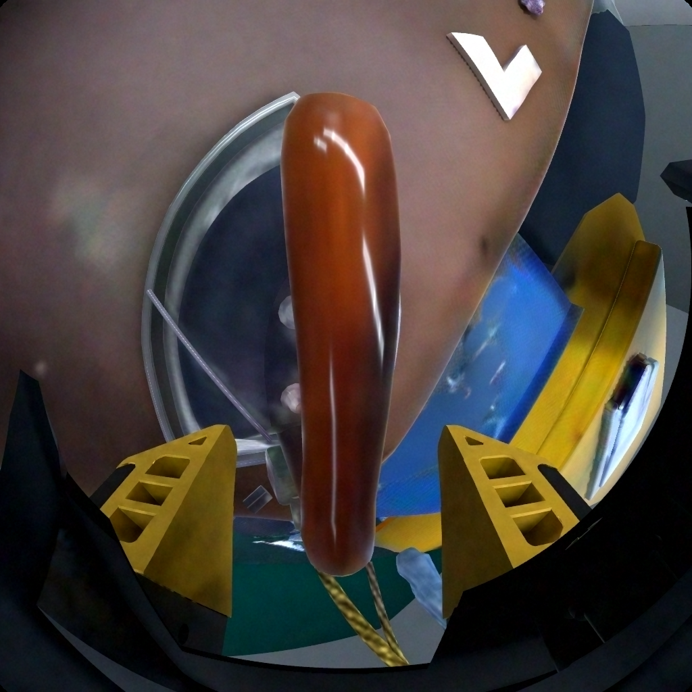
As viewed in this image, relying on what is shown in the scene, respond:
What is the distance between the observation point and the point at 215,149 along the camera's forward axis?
0.114m

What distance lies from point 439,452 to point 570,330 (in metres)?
0.290

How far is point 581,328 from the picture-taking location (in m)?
0.400

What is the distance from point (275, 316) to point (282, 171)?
6.5 centimetres

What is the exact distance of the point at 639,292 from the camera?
0.340 meters

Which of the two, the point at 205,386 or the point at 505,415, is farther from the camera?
the point at 505,415

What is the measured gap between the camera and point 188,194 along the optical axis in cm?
12.3

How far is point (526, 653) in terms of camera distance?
1.4cm

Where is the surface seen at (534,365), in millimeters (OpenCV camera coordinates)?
(199, 21, 313)

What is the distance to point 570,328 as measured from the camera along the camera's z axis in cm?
30.3

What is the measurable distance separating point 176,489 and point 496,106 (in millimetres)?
267

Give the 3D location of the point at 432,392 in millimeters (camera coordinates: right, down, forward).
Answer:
(67, 36, 250)

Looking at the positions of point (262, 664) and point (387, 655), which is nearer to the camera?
point (262, 664)

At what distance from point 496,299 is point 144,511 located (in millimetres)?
257

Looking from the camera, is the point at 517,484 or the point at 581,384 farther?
the point at 581,384

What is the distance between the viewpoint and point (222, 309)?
12.4cm

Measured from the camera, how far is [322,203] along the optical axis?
0.227 ft
